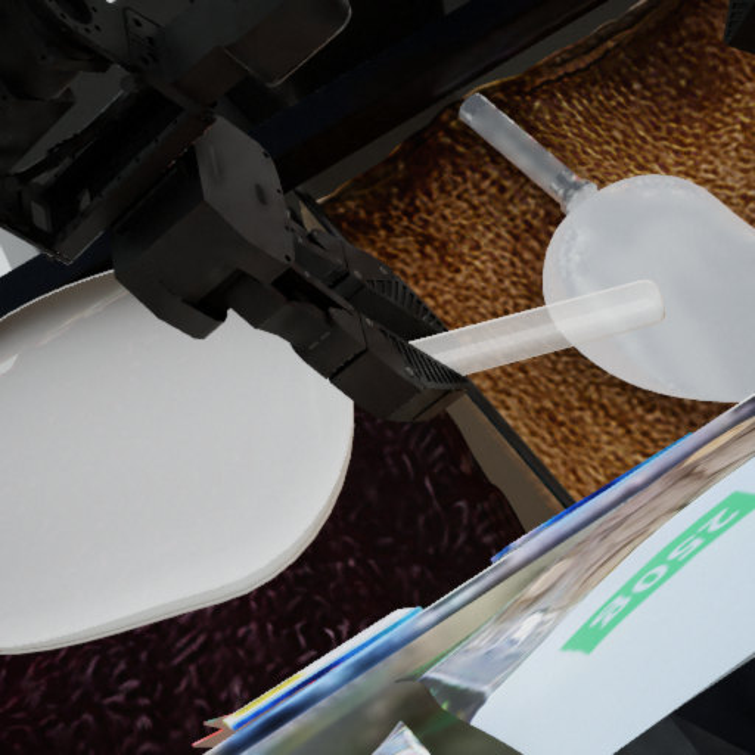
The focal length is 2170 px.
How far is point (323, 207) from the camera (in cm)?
133.7
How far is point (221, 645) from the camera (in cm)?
122.0
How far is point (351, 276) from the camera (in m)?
0.98
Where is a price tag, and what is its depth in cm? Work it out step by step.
Position in the image: (251, 711)
Endpoints: (227, 726), (414, 607)
Apparent size = √((414 − 227)² + (726 − 607)²) = 222 px
True size ≈ 6.7 cm
Depth = focal length × true size ÷ apparent size = 2170 × 6.7 ÷ 222 = 65.5 cm
